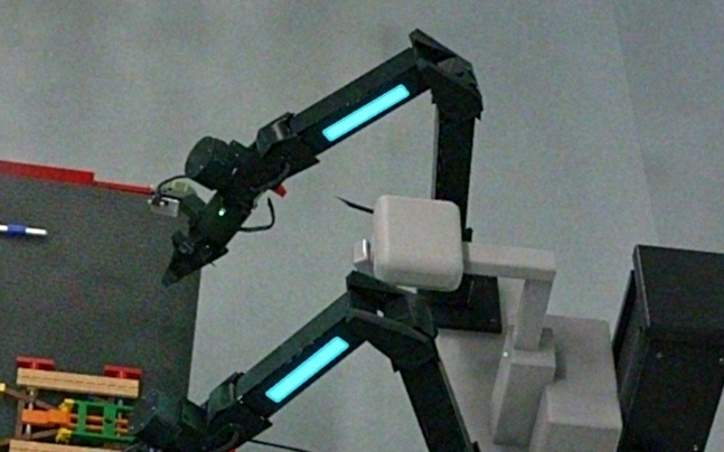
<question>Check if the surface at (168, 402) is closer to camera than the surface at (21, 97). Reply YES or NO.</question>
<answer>YES</answer>
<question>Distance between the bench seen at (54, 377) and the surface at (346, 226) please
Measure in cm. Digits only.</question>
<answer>175</answer>
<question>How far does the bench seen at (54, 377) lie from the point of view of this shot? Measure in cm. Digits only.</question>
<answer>356</answer>
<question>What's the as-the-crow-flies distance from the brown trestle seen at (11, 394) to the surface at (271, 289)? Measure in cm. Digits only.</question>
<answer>157</answer>
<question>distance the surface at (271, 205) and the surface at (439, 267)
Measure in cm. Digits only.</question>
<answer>34</answer>
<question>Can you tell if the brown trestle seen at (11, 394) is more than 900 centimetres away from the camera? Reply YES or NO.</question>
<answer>NO</answer>
